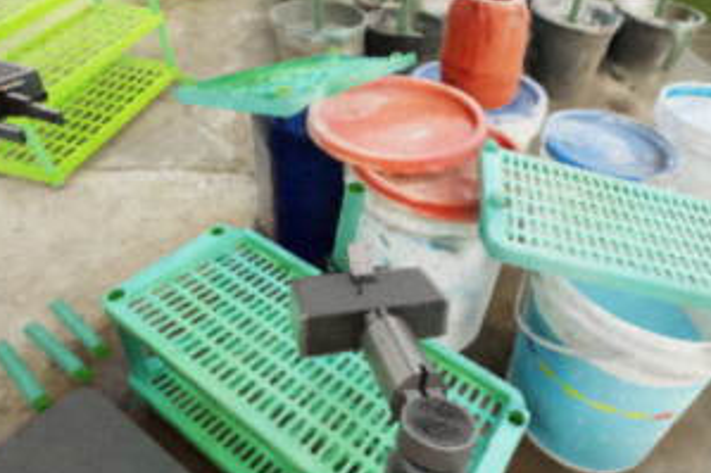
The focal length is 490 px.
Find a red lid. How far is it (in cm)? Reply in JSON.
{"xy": [365, 112], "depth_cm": 88.6}
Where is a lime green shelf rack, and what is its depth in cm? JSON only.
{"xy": [46, 172], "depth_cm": 116.4}
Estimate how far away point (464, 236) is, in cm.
73.0
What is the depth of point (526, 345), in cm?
77.4
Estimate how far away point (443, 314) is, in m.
0.51
